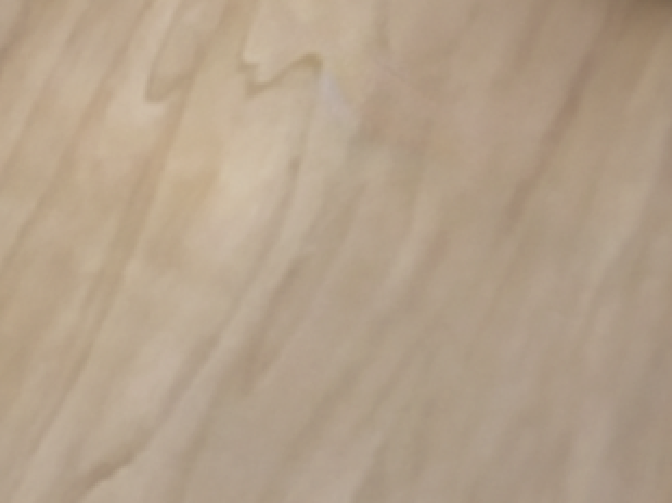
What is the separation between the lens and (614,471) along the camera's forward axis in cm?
100.9

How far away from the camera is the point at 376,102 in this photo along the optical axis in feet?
3.438

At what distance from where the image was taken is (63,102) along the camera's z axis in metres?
1.055

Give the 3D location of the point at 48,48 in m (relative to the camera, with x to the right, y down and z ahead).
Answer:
(-0.084, -0.059, 1.061)

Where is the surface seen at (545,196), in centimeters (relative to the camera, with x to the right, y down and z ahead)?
(6.0, -1.6, 103.5)

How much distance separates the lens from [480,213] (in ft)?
3.396

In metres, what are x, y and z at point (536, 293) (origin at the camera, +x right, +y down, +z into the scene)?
(0.057, 0.012, 1.026)

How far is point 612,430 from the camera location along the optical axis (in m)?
1.013

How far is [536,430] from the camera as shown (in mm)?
1014

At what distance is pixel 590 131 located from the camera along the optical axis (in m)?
1.040

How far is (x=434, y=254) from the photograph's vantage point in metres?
1.032

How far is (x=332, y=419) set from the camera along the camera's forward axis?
40.15 inches
